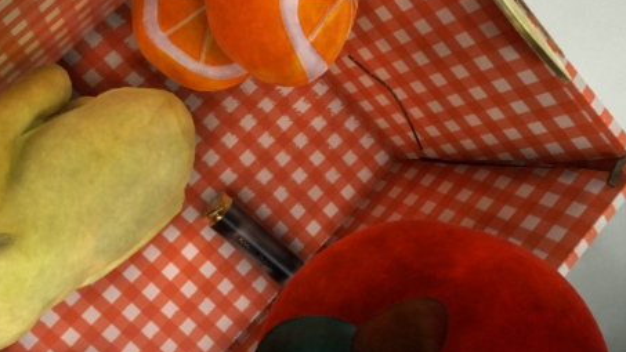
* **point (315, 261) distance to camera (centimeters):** 15.8
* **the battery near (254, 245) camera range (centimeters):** 26.1
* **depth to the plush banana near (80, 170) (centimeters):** 19.9
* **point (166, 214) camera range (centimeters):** 23.8
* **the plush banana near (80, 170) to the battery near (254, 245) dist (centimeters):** 8.3
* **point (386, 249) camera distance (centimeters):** 14.8
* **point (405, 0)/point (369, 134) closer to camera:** point (405, 0)
